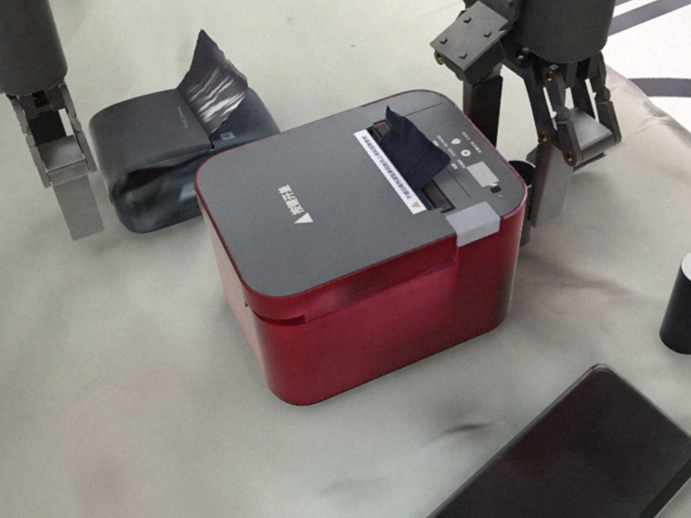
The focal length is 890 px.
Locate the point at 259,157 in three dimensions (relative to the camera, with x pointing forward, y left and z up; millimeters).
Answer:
(503, 48, 57)

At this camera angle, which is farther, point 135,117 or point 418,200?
point 135,117

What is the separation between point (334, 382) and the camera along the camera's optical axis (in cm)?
49.6

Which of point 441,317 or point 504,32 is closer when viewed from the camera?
point 504,32

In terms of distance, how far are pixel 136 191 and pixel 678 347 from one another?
346mm

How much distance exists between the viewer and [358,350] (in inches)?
19.10

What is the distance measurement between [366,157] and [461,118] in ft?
0.21

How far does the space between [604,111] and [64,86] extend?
0.29m

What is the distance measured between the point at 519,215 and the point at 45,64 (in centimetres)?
26.6

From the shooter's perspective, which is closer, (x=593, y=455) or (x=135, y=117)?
(x=593, y=455)

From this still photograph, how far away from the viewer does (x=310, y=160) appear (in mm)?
499

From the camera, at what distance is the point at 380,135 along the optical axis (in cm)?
51.1

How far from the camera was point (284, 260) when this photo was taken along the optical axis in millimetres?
449

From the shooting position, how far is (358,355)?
0.49 m

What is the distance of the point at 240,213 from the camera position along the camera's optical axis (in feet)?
1.55

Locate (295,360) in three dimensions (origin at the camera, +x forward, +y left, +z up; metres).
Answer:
(0.470, 0.026, -0.054)

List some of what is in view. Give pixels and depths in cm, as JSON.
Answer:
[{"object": "dark paper strip", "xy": [415, 153], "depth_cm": 48.7}, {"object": "grey portable printer", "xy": [171, 142], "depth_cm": 58.7}]

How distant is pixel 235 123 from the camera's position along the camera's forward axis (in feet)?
2.01
